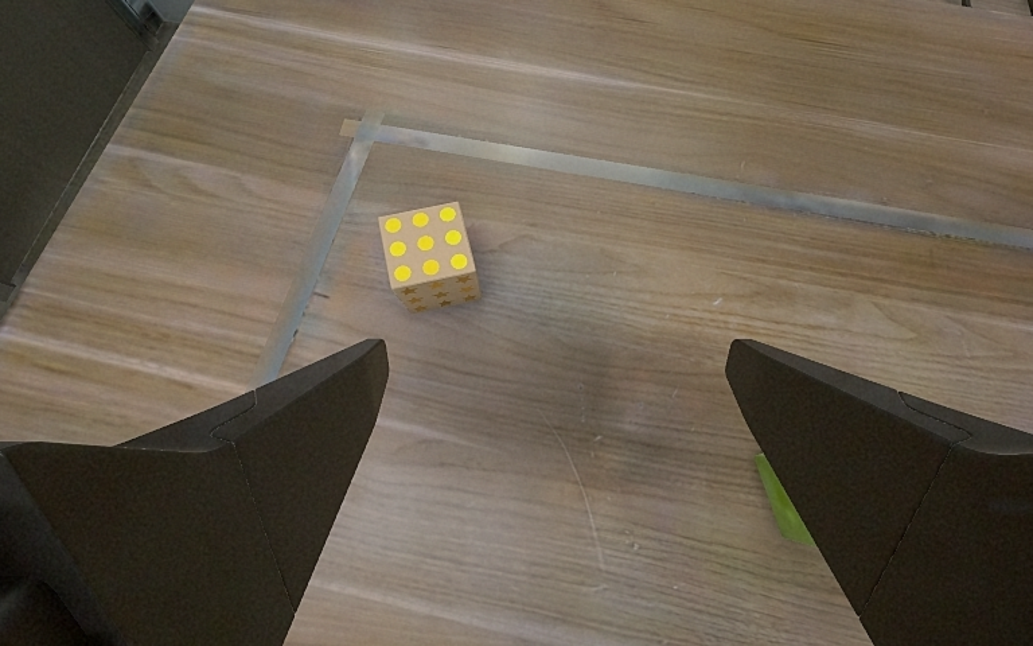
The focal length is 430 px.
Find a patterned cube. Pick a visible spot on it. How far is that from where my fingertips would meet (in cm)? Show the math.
Where the fingertips would meet: pixel (557, 358), depth ≈ 11.0 cm
Patterned cube: pixel (418, 276), depth ≈ 28.2 cm
Ahead = object depth - fingertip depth = 28.2 - 11.0 = 17.2 cm
Right of the fingertips ≈ -7.5 cm
Down from the fingertips ≈ -4.0 cm
Distance = √(ahead² + right² + down²) = √(17.2² + (-7.5)² + (-4.0)²) = 19.2 cm
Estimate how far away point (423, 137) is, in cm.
38.2
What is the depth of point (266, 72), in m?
0.403
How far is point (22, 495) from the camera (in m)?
0.036
